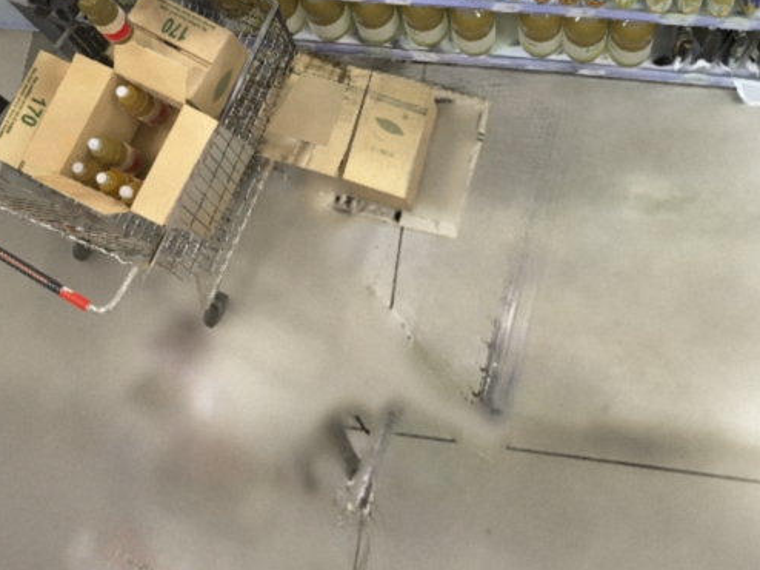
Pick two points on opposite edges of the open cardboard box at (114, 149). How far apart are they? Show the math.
Physical size ~ 43.9 cm
Opposite edges: (87, 206), (162, 55)
Size in the image = sqrt((162 - 87)**2 + (206 - 55)**2) = 169 px
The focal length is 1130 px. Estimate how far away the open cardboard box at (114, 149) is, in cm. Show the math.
Depth = focal length * physical size / size in the image = 1130 * 43.9 / 169 = 293.5 cm
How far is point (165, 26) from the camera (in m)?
3.411
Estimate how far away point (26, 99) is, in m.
3.124
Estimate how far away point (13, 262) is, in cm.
297.5
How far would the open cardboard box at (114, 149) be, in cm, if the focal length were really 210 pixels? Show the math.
Depth = focal length * physical size / size in the image = 210 * 43.9 / 169 = 54.6 cm
